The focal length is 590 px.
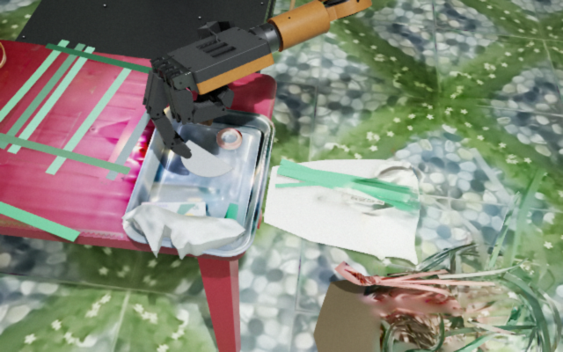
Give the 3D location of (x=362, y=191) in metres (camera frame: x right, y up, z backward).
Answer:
(0.215, -0.041, -1.550)

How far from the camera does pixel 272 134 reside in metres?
1.037

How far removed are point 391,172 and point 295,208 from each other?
0.292 m

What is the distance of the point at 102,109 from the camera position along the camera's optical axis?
3.521ft

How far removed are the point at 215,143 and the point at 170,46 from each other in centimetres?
39.8

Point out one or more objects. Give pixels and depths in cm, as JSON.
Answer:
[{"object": "white sack", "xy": [335, 228], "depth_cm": 148.5}, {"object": "small tape roll", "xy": [239, 140], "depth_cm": 103.2}, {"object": "long green strip", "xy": [29, 219], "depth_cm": 91.4}, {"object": "white crumpled rag", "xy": [176, 226], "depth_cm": 86.4}, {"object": "grey half disc", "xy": [208, 164], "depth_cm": 100.3}]

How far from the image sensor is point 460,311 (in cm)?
135.4

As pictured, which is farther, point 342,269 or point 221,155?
point 342,269

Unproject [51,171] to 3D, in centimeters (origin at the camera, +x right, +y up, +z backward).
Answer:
(-38.2, 0.8, -97.6)

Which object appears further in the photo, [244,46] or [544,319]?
[544,319]

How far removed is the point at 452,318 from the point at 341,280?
0.268 metres

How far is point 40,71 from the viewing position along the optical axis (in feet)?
3.693

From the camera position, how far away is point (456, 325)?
1.330 m

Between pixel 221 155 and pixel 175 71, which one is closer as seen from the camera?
pixel 175 71

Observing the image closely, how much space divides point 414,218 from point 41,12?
3.428ft

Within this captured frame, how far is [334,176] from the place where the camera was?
1.571 m

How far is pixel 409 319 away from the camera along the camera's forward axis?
132.1 cm

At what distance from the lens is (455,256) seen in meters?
1.467
